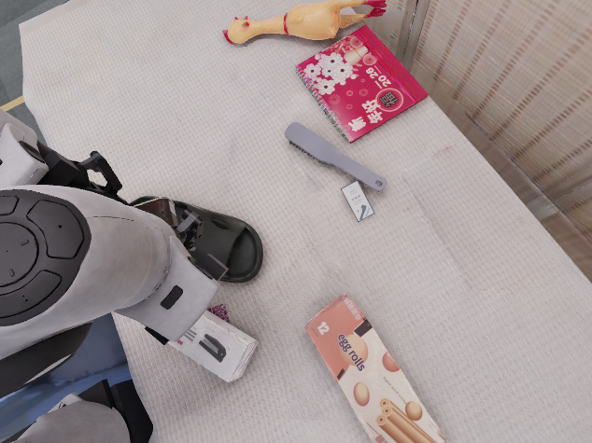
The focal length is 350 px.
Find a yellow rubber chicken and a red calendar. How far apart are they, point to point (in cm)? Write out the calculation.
Yellow rubber chicken: at (313, 25), depth ≈ 70.3 cm
Red calendar: at (348, 89), depth ≈ 69.7 cm
Offset across the image ≈ 14.9 cm
Depth offset = 70.3 - 69.7 = 0.6 cm
Straight-line distance = sqrt(offset across the image^2 + depth offset^2) = sqrt(14.9^2 + 0.6^2) = 14.9 cm
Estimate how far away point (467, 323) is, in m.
0.554
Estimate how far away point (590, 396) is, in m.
0.502
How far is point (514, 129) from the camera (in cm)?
77.0
